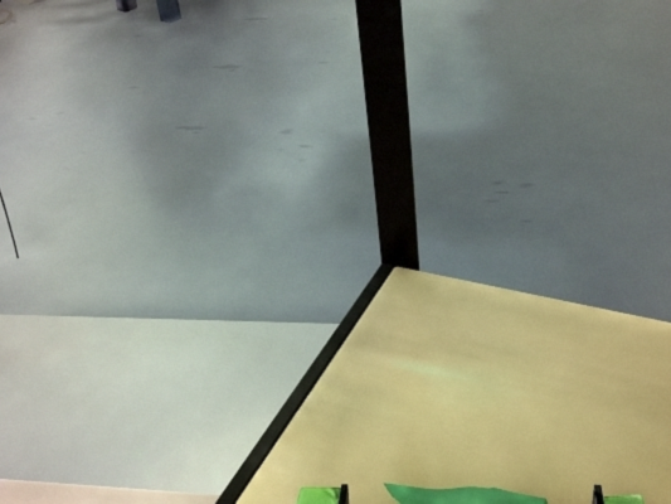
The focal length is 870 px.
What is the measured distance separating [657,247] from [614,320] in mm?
1816

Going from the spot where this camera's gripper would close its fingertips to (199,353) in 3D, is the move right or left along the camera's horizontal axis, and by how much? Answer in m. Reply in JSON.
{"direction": "left", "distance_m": 0.302}

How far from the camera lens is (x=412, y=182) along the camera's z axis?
8.99 inches

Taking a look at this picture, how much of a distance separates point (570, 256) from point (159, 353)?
916mm

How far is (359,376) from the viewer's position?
0.208 metres

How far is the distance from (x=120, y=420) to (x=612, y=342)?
5.056ft

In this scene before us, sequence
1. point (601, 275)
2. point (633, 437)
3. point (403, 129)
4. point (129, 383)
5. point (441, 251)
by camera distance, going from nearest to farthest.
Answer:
point (633, 437) → point (403, 129) → point (129, 383) → point (601, 275) → point (441, 251)

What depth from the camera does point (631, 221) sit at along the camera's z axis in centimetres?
200.6

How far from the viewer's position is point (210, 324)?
1852 mm

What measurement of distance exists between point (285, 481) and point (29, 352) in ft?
5.841

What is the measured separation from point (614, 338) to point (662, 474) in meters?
0.042

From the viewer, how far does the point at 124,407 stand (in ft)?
5.482

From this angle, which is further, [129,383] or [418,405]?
[129,383]

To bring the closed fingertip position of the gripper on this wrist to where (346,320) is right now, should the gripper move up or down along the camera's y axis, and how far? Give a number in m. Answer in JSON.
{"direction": "up", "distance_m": 0.031}

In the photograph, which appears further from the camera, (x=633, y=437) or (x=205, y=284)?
(x=205, y=284)

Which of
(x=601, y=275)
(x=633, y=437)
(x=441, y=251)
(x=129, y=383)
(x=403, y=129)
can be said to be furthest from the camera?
(x=441, y=251)

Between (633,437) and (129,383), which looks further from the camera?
(129,383)

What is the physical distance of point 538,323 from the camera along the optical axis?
0.713 feet

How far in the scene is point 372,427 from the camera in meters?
0.194

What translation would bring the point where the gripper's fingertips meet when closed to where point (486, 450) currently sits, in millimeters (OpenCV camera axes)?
(10, -6, 35)

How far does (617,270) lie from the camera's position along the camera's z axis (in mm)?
1864

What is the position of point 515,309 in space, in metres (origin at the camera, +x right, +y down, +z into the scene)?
(0.046, 0.015, 0.223)

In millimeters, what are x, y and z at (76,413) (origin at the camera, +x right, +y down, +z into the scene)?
(-502, 313, 1670)

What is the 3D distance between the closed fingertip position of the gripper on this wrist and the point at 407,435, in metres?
0.042

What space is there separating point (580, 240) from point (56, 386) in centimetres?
117.9

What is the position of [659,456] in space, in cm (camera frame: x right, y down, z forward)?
(6.7, 4.2, 18.0)

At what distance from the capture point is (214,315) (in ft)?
6.153
